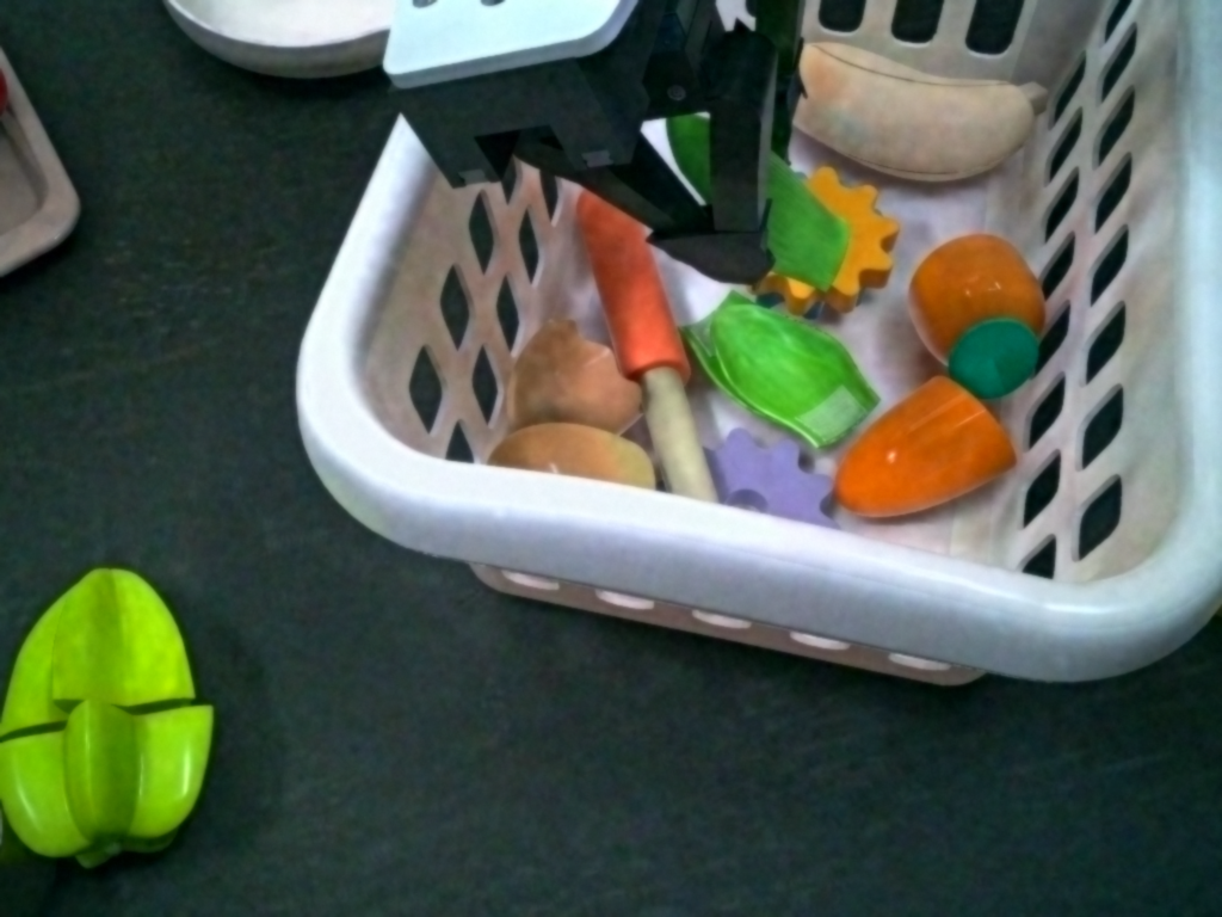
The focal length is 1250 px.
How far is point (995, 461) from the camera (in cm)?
34.7
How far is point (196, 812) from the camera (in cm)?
33.1
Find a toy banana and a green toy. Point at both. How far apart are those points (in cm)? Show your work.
Toy banana: pixel (878, 99), depth ~ 40.2 cm
Green toy: pixel (772, 368), depth ~ 38.6 cm
Offset in the image plane ~ 9.5 cm
Depth offset = 40.2 - 38.6 = 1.6 cm
Distance = sqrt(offset in the image plane**2 + depth offset**2) = sqrt(9.5**2 + 1.6**2) = 9.6 cm
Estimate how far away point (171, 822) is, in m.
0.303
